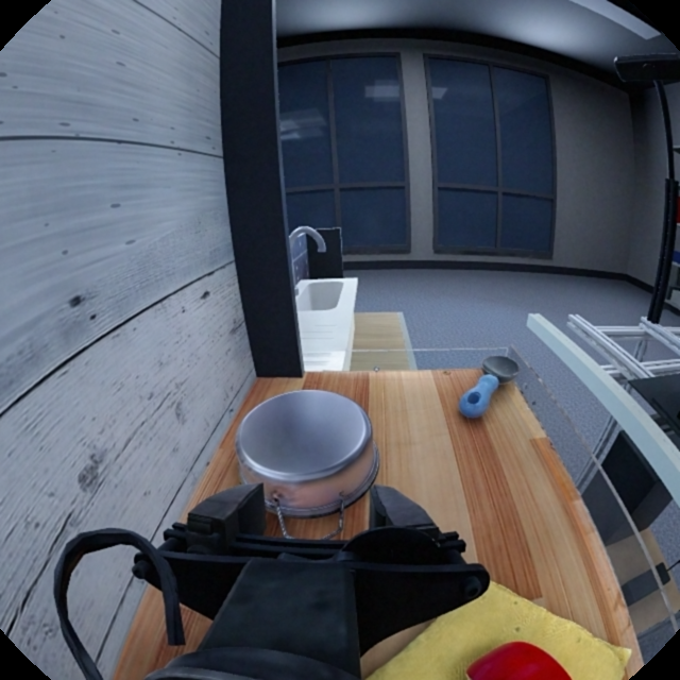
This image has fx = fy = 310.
| Tool tip up/down in camera frame to the blue-handled utensil | Up. |
| end effector line-up move for the silver metal pot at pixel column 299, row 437 | 15 millimeters left; 25 millimeters up. |
| the spot at pixel column 452, row 527 camera distance | 140 millimeters. |
| finger alignment to the spot at pixel column 452, row 527 | 71 millimeters right; 25 millimeters down. |
| the blue-handled utensil distance along gripper axis | 137 millimeters. |
| the spot at pixel column 485, row 461 lateral position vs fingertips | 107 millimeters right. |
